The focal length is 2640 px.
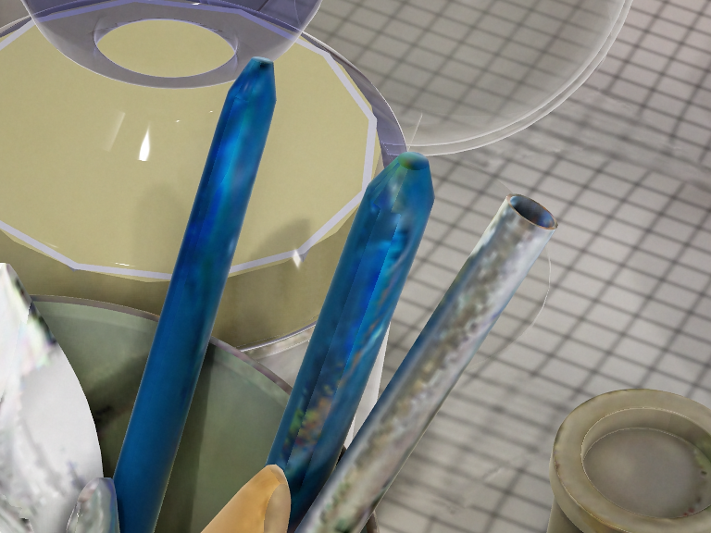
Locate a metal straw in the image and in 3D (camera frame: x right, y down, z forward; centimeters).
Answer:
[421,397], at (0.9, 1.7, 34.7)

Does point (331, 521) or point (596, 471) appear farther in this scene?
point (596, 471)

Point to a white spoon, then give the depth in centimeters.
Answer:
(11,377), 37.0 centimeters

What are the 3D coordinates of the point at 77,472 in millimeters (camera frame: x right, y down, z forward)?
(-40, 30, 379)

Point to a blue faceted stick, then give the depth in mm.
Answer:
(392,202), 341 mm

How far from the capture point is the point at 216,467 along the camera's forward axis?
39.6 cm

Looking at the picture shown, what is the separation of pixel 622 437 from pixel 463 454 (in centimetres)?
6.5

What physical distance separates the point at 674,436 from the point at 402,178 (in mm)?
130

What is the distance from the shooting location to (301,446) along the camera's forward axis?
35.9 cm

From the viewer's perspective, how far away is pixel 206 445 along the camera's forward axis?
0.395 m

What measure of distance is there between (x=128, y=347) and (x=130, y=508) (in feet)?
0.080

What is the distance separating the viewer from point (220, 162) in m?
0.368

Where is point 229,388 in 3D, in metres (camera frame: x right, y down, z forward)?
(-0.019, 0.018, 0.387)

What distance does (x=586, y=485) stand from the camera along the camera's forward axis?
437 millimetres

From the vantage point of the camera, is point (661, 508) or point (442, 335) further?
point (661, 508)

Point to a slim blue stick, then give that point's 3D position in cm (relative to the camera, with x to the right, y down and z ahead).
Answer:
[256,100], at (-1.4, -2.3, 36.6)

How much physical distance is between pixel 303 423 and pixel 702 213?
0.757ft

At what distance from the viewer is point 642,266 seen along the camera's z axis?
0.556 metres

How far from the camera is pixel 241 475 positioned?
0.393 m

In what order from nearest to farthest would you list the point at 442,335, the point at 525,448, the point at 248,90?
the point at 442,335 < the point at 248,90 < the point at 525,448

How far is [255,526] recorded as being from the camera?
275mm
